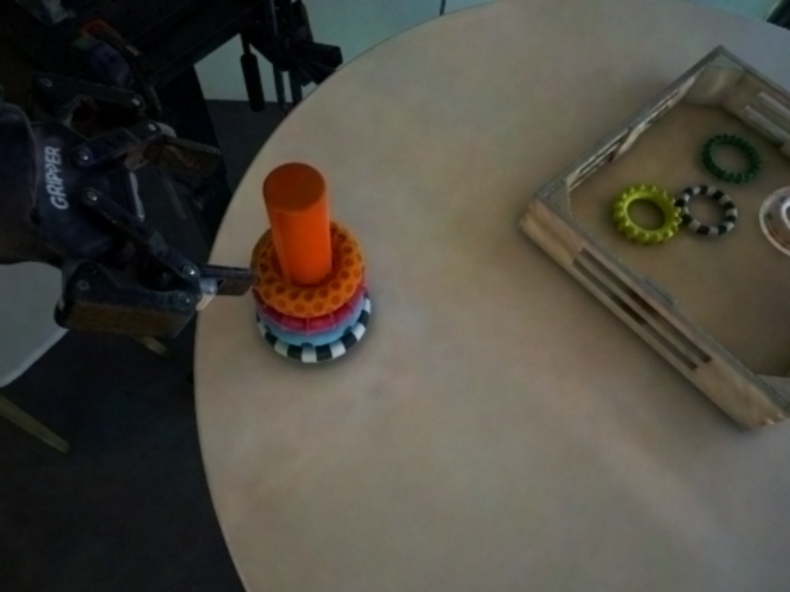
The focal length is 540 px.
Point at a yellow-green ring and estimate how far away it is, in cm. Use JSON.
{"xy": [660, 237], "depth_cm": 53.5}
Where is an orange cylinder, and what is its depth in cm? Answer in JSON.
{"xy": [310, 220], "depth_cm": 33.5}
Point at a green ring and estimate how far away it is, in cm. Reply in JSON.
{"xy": [755, 168], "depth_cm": 57.0}
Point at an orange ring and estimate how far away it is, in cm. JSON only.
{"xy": [313, 301], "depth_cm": 40.5}
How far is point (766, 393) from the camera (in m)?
0.436
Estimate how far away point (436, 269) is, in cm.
53.2
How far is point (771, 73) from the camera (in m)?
0.639
